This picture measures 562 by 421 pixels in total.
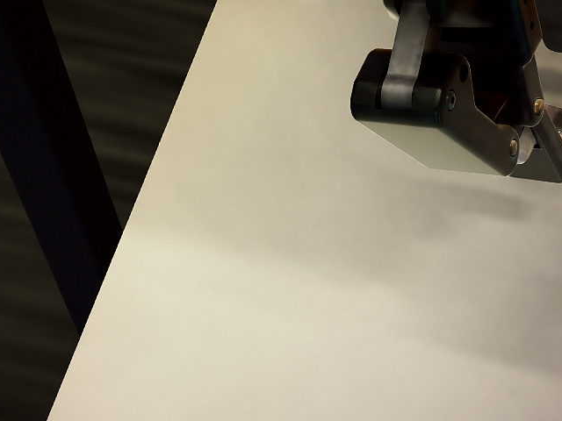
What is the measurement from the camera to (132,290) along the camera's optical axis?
27.40 inches

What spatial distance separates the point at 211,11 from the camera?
1694 mm

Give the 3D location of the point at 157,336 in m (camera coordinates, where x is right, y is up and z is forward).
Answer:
(-0.039, -0.039, 0.688)

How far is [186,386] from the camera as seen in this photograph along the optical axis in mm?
679

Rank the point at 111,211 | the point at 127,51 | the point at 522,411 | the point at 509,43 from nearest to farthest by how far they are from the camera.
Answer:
the point at 509,43 → the point at 522,411 → the point at 111,211 → the point at 127,51

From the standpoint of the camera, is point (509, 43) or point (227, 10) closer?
point (509, 43)

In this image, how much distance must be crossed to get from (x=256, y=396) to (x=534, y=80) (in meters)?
0.132

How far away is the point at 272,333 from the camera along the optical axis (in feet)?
2.247

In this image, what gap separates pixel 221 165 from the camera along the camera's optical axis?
714 millimetres

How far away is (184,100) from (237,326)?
0.084m

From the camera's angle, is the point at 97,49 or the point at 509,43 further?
the point at 97,49

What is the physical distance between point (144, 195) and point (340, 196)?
63 millimetres

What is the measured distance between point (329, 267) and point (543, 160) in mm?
79

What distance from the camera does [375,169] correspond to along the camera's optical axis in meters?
0.708

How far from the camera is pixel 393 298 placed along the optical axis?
2.252 ft

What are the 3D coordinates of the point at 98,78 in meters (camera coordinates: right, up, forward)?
(-0.139, 0.100, 1.676)

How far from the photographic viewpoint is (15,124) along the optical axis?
1265mm

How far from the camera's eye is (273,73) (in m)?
0.727

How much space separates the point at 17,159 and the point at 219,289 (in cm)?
63.1

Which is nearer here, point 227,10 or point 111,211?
point 227,10

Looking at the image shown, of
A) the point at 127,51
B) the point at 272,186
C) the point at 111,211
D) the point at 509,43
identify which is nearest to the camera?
the point at 509,43

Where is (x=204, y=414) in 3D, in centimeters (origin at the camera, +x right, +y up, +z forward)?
(-2.4, -6.3, 67.5)

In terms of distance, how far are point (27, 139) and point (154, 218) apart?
58.2 cm
